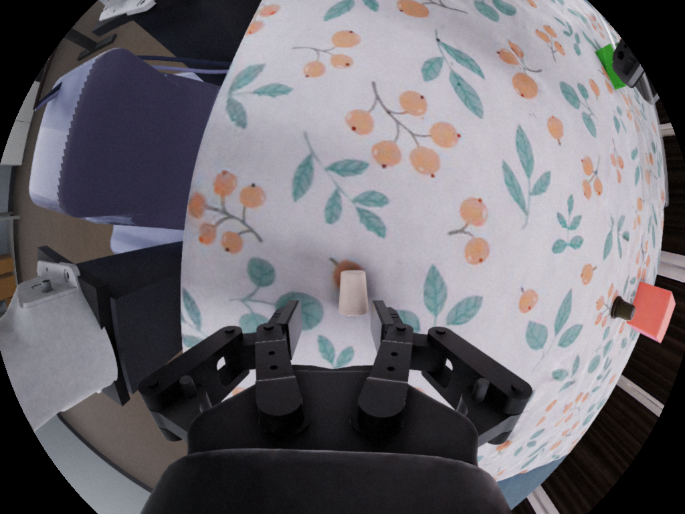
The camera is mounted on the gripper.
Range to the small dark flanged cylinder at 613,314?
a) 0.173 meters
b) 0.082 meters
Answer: a)
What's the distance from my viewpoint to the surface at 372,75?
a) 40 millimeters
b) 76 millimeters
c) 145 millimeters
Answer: c)
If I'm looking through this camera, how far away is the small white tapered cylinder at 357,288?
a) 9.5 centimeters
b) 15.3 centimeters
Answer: b)
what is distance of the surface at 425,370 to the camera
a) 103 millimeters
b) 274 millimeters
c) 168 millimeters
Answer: a)
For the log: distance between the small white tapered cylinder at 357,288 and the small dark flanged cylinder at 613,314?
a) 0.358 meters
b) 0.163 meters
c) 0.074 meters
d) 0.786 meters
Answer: a)
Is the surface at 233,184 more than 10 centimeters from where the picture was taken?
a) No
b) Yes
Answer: b)
